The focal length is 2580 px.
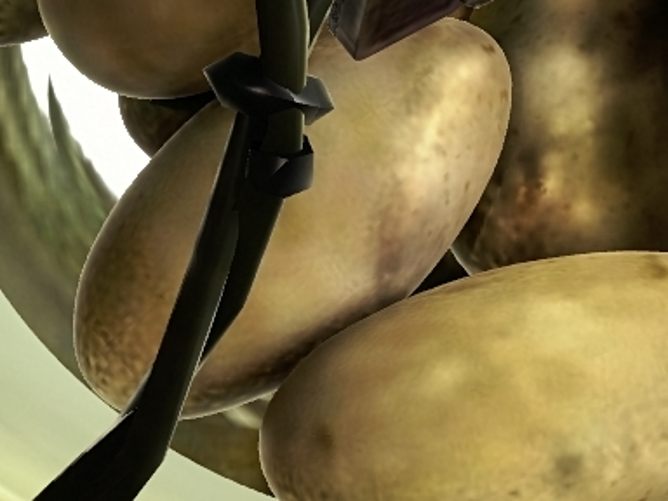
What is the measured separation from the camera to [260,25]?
248 millimetres

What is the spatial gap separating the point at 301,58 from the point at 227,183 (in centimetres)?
1.6

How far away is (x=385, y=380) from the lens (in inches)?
16.12

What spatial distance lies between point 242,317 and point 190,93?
0.135ft

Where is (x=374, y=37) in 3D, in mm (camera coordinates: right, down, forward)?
(6, -33, 404)

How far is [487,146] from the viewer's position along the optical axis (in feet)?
1.444

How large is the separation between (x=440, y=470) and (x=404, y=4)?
7.3 cm

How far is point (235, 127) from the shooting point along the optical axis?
0.255m

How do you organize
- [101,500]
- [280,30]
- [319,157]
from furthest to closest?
[319,157]
[101,500]
[280,30]

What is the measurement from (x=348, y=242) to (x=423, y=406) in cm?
3.5

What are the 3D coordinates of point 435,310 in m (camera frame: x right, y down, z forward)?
(0.017, 0.010, 0.420)

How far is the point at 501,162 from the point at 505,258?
0.017m

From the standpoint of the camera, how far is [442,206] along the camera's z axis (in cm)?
43.4

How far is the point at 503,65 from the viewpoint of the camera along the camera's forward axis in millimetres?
446

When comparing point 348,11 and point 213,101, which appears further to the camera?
point 213,101

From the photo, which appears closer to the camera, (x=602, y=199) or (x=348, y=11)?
(x=348, y=11)

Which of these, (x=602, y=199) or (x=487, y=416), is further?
(x=602, y=199)

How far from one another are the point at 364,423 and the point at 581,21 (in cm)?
9.4

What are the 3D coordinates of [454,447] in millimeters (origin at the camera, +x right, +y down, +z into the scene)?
(19, 31, 403)

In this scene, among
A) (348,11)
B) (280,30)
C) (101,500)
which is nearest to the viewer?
(280,30)

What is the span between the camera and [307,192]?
1.390ft

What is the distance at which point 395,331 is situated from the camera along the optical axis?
1.370ft

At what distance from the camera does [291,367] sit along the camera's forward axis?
1.423ft
